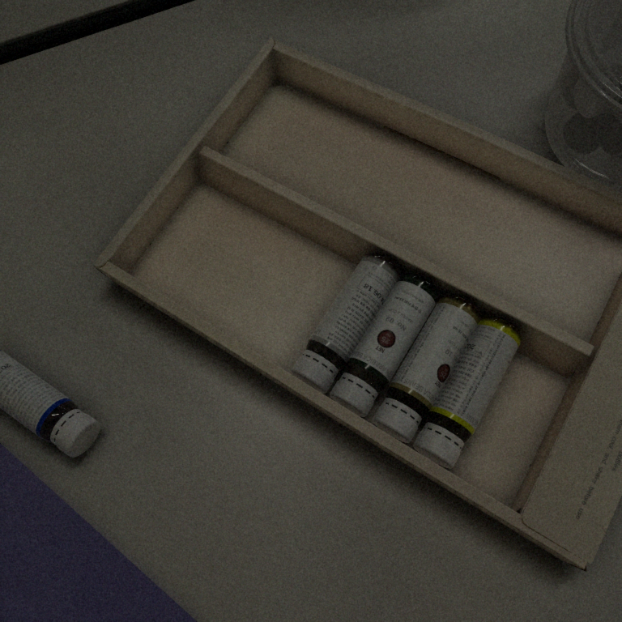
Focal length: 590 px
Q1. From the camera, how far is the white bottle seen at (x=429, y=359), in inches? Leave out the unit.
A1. 11.6

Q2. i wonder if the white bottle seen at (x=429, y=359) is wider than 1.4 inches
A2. nope

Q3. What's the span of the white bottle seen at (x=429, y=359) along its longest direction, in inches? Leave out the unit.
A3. 2.5

